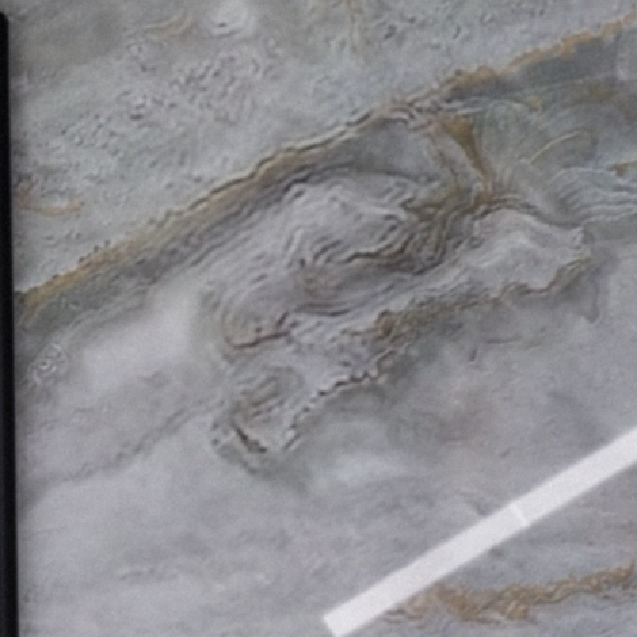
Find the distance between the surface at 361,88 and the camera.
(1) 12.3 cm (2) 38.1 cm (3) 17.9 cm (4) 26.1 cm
3
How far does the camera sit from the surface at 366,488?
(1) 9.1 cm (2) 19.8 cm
2
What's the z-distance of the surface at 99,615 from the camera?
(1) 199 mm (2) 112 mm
1
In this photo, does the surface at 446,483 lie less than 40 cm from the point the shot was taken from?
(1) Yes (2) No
1
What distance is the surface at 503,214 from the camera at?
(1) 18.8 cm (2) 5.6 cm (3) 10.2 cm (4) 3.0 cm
1
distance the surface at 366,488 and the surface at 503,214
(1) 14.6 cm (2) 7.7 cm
2
